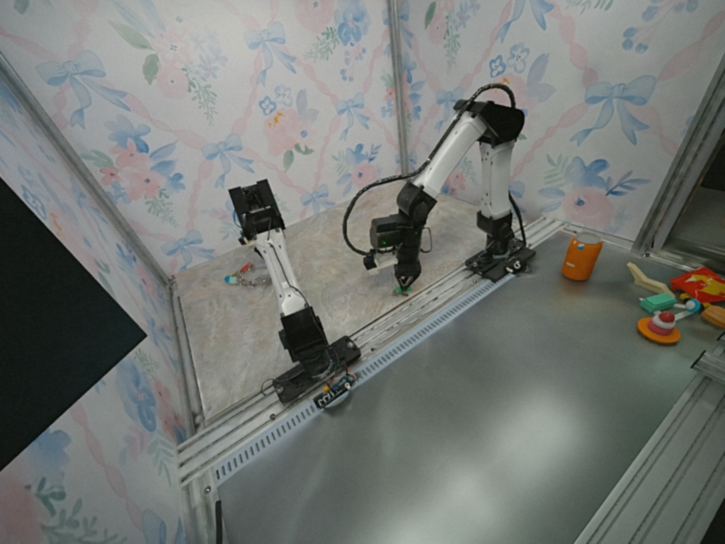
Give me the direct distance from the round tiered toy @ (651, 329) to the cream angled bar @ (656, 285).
159 mm

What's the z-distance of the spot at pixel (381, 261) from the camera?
788 mm

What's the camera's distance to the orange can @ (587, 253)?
712 mm

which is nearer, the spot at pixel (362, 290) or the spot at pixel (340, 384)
the spot at pixel (340, 384)

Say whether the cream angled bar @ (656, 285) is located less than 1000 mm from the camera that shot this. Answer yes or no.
yes

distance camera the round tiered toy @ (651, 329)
605 mm

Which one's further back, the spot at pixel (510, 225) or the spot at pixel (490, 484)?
the spot at pixel (510, 225)

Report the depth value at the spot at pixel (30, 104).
760 mm

